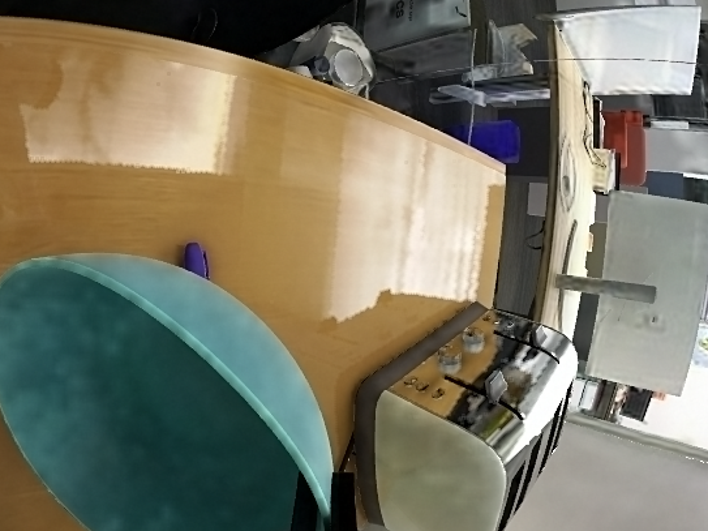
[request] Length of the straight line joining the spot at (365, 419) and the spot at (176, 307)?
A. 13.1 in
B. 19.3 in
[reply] A
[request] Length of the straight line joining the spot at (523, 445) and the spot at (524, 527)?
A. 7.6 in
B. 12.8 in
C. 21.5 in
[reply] B
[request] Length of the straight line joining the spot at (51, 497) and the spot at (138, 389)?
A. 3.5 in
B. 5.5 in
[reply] B
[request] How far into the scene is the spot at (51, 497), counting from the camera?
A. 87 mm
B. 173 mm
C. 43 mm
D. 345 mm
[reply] B
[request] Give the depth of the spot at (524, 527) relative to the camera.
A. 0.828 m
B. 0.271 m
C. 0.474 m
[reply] C
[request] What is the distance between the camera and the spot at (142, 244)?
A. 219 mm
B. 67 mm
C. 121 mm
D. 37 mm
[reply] A
